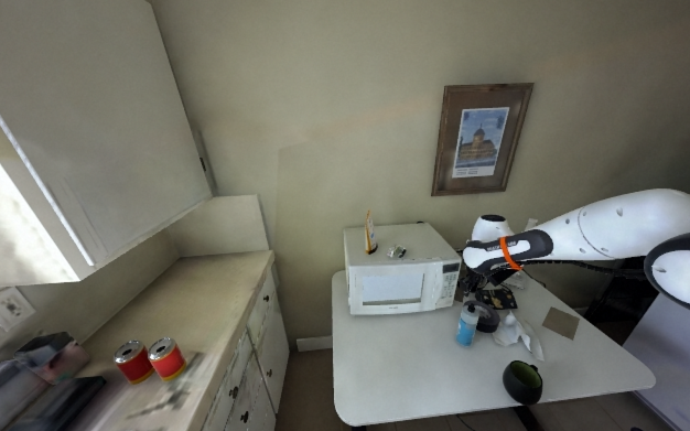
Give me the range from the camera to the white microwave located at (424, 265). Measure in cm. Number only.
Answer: 95
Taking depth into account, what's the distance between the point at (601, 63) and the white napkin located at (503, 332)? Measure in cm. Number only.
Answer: 142
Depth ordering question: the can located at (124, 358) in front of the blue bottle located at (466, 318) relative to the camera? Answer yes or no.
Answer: yes
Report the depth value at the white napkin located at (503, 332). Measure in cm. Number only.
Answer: 96
